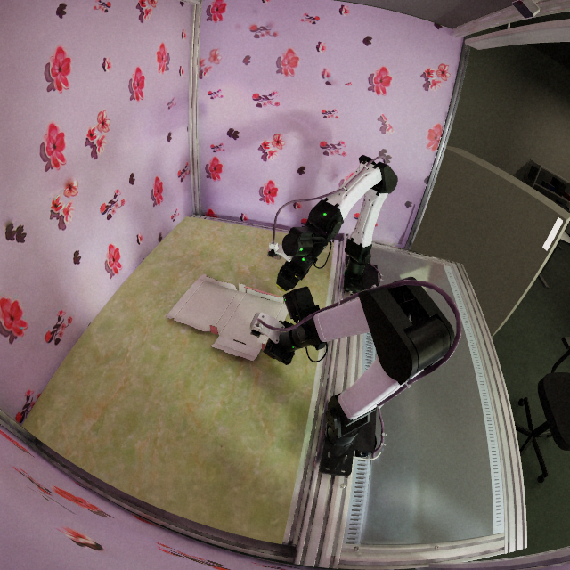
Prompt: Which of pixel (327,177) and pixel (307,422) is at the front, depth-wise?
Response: pixel (307,422)

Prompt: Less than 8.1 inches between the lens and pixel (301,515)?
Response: no

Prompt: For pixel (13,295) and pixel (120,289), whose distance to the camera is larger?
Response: pixel (120,289)

